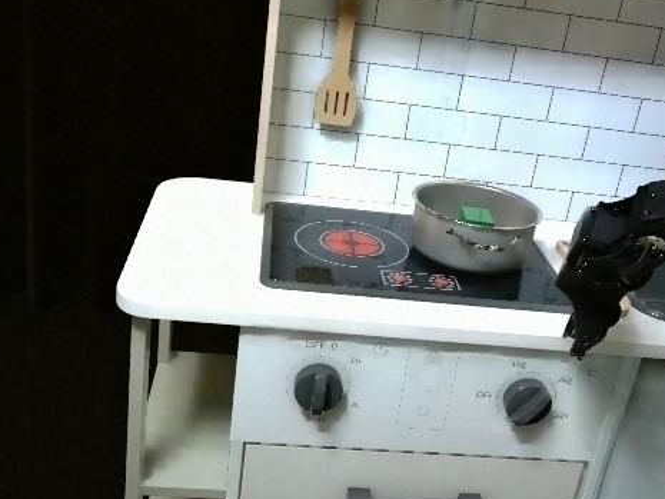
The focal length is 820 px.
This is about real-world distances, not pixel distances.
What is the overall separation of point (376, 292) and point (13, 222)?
117.6 cm

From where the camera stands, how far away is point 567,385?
68.7 centimetres

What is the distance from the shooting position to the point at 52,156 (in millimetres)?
1567

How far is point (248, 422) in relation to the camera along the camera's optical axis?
68.3 centimetres

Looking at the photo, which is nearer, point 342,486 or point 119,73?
point 342,486

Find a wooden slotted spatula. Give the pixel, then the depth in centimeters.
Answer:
[339,75], 81.1 centimeters

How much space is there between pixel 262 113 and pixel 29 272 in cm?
107.0

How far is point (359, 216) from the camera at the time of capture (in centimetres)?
83.4

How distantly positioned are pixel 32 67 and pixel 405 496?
1116 millimetres

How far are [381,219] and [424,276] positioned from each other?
131 millimetres

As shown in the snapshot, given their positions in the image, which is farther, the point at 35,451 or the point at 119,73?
the point at 119,73

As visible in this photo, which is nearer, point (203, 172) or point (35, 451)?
point (35, 451)

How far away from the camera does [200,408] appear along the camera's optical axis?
32.63 inches

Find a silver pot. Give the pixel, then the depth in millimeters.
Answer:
(494, 253), 718 millimeters

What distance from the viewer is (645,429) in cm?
71.0

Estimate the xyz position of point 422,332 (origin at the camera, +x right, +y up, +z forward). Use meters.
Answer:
(0.071, -0.065, 0.647)

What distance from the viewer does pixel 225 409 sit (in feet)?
2.728

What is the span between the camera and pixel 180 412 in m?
0.819

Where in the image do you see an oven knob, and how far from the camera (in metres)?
[534, 399], 0.670 metres

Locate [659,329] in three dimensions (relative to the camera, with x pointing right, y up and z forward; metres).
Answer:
(0.278, -0.068, 0.690)
